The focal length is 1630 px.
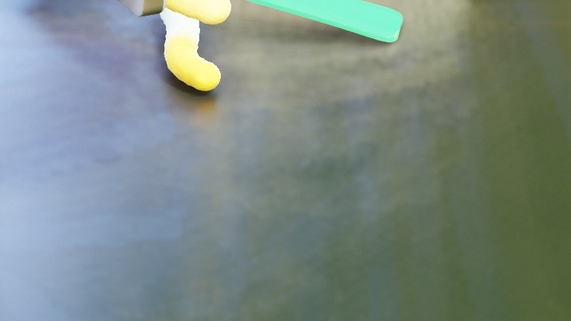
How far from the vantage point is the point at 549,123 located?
1.618 ft

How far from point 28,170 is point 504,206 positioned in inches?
5.18

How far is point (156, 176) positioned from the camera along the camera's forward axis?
1.478 ft

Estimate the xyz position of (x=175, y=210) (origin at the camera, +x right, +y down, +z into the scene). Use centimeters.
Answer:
(-2.9, 1.3, 43.5)

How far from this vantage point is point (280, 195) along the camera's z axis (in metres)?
0.446

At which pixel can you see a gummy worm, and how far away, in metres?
(195, 70), 0.493 metres

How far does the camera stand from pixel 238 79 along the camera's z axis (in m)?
0.506

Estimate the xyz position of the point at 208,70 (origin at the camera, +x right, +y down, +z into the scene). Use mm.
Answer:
(-23, -27, 492)

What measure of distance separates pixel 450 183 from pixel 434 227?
2.5 centimetres

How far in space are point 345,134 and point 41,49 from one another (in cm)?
10.5

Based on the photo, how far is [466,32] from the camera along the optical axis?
0.548m

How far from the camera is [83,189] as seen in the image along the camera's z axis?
442 millimetres

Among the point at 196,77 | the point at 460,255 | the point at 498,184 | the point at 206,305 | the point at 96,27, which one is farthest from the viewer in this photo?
the point at 96,27

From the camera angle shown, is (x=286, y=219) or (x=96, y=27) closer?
(x=286, y=219)

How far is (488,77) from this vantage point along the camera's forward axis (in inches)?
20.41

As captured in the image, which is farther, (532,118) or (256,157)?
(532,118)

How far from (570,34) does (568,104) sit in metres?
0.053

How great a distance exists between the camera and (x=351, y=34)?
0.540 meters
